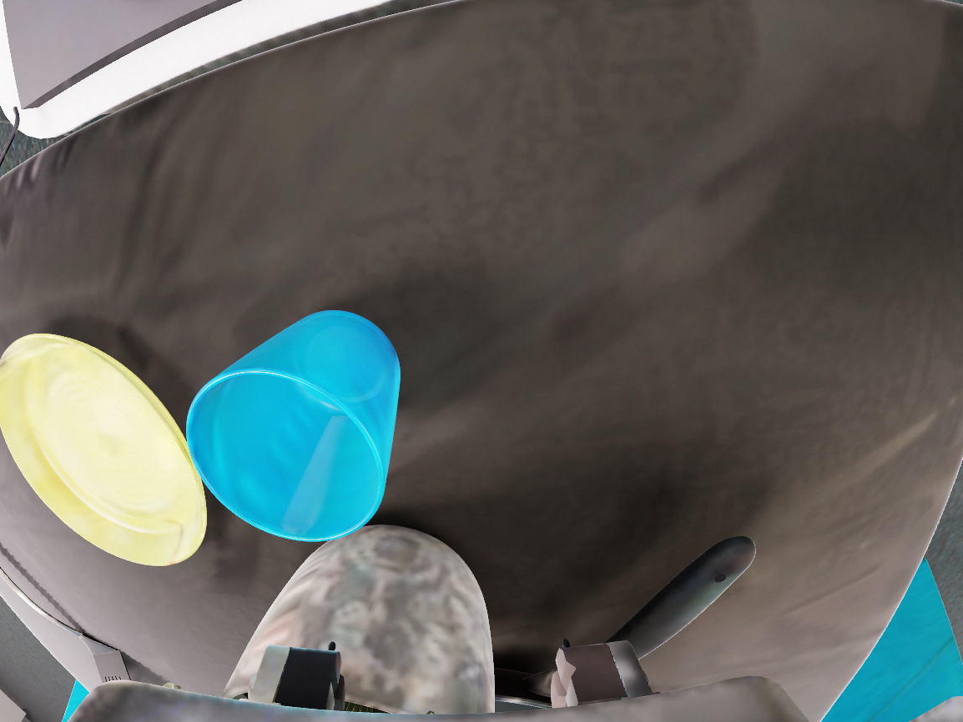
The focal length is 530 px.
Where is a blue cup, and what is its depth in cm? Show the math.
Pixel: (299, 468)
Edges: (274, 535), (305, 316)
Apparent size = √((305 − 274)² + (535 − 316)²) = 221 px
Real size ≈ 8.8 cm
Distance from the camera = focal length × real size / apparent size = 530 × 8.8 / 221 = 21.1 cm
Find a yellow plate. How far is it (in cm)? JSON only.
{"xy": [91, 482], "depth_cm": 32.7}
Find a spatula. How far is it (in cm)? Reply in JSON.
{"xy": [110, 664], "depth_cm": 47.1}
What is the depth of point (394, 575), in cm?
23.7
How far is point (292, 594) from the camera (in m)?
0.235
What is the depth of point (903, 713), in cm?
51.2
